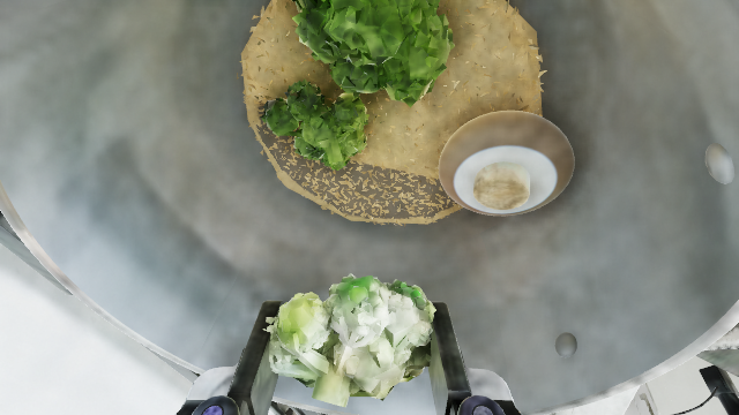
* **depth of the green vegetable @ x=378, y=323:** 11.3 cm
* **camera-to-small broccoli floret @ x=348, y=118 distance:** 16.3 cm
* **the green vegetable @ x=378, y=323 grasp width:** 5.6 cm
